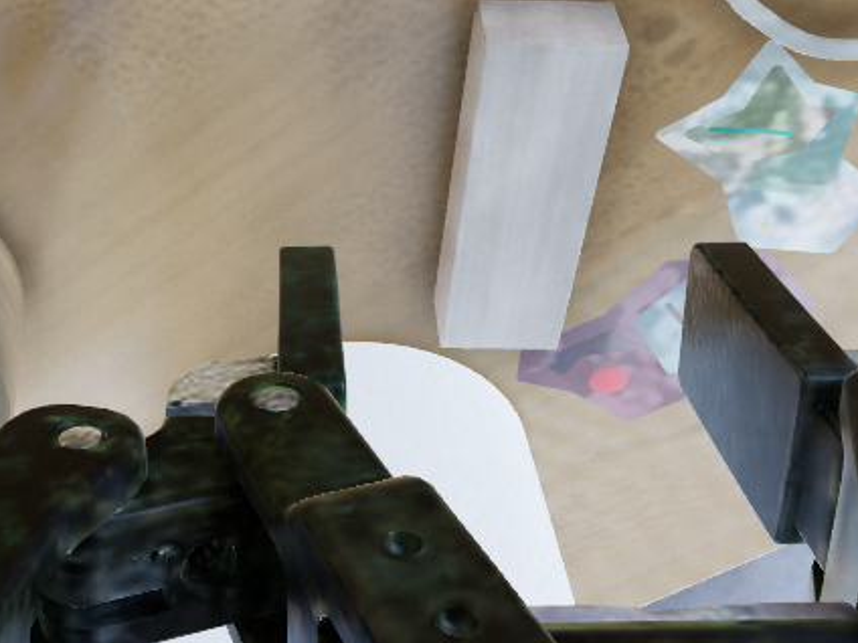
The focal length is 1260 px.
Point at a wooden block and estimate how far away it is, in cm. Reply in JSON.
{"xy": [517, 267], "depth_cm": 24.6}
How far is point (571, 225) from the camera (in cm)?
23.9
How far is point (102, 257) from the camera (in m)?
0.26
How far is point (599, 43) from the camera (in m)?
0.21
